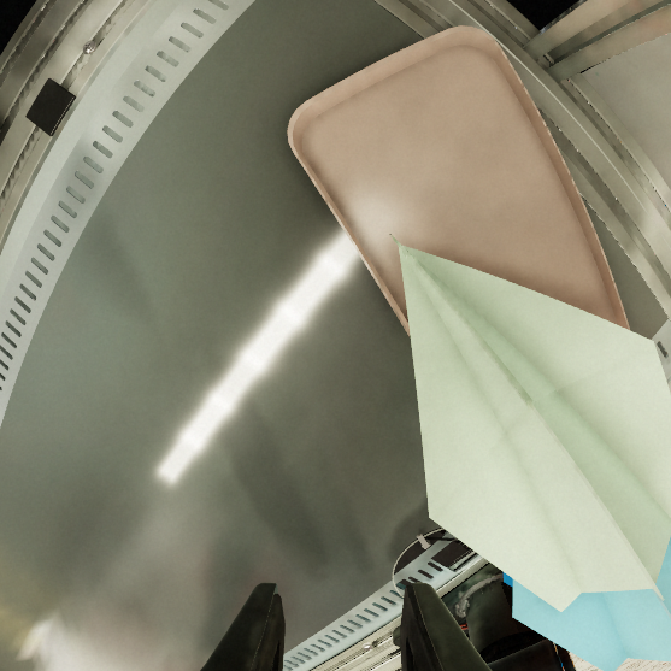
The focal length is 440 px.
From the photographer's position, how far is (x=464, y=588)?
12.31 inches

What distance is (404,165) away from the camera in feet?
0.74

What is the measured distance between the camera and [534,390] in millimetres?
172

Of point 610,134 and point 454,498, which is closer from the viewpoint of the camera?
point 454,498

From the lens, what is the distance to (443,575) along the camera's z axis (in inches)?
12.49

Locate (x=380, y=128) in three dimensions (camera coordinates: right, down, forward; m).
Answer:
(0.023, -0.112, 0.219)

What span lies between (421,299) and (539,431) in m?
0.08

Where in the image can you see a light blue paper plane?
(625, 619)

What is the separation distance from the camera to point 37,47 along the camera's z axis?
0.669 feet

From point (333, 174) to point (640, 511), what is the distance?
0.753ft

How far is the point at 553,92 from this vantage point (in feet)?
0.70

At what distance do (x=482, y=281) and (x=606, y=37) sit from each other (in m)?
0.14

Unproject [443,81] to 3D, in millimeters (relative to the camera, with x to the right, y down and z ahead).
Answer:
(57, -141, 210)

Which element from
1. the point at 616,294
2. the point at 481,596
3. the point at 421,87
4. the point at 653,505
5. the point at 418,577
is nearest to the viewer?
the point at 653,505

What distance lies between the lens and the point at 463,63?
20.6 centimetres

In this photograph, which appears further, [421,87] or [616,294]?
[616,294]

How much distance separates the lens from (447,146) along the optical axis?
8.69 inches

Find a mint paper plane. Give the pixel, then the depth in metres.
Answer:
(519,429), 0.179 metres

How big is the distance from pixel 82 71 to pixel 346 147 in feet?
0.58
